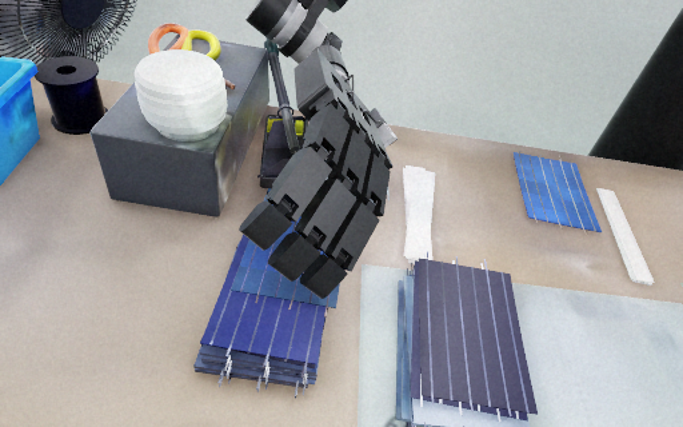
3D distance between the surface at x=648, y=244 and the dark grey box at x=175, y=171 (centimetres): 63.5
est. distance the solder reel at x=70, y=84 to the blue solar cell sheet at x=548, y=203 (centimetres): 67.7
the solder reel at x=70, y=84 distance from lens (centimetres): 58.6
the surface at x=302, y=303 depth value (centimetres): 44.7
